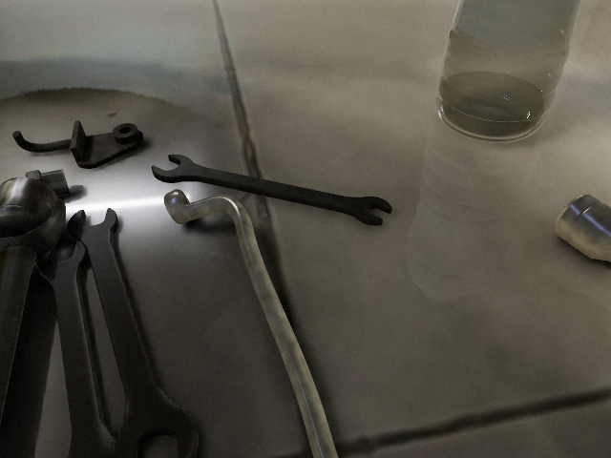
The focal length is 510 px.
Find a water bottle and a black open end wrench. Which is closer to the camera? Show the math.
Water bottle: at (486, 81), depth: about 25.0 cm
Black open end wrench: at (143, 422), depth: about 15.4 cm
Compare the depths: 15.4 < 25.0
Closer to the camera: black open end wrench
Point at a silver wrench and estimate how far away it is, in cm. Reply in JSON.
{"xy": [211, 204], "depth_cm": 21.4}
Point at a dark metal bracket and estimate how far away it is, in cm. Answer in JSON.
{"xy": [91, 149], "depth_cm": 26.4}
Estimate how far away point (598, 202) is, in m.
0.207
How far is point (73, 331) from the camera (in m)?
0.179
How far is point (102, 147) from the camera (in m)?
0.265
